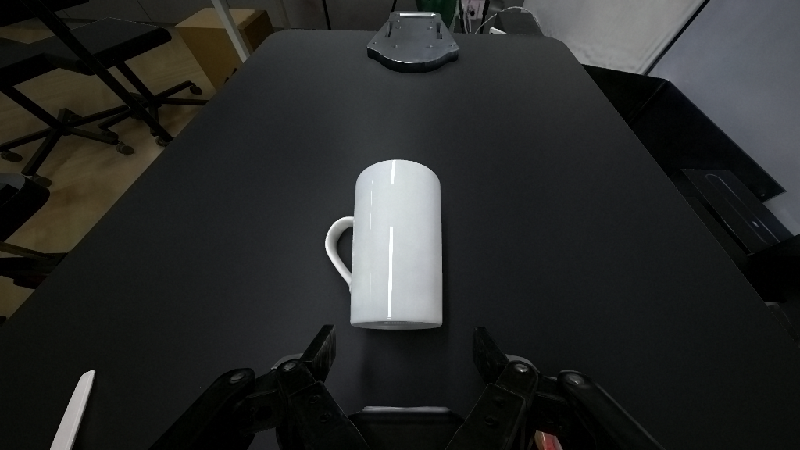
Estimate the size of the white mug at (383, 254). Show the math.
True span ~ 13.6 cm
Opposite edges: (383, 160), (383, 328)
Apparent span = 328 - 160 = 168 px
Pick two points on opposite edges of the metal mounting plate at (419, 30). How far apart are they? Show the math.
True span ~ 18.4 cm
Opposite edges: (368, 42), (456, 42)
Apparent span = 456 - 368 = 88 px
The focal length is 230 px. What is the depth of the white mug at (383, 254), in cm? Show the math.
Distance = focal length * true span / apparent span = 230 * 13.6 / 168 = 18.6 cm
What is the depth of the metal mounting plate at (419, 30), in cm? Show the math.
Distance = focal length * true span / apparent span = 230 * 18.4 / 88 = 48.1 cm
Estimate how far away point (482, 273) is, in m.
0.23
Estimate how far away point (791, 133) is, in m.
0.47
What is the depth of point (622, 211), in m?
0.27
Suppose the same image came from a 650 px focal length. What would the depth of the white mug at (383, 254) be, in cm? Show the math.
Distance = focal length * true span / apparent span = 650 * 13.6 / 168 = 52.6 cm
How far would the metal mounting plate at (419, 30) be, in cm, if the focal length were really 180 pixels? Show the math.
Distance = focal length * true span / apparent span = 180 * 18.4 / 88 = 37.6 cm
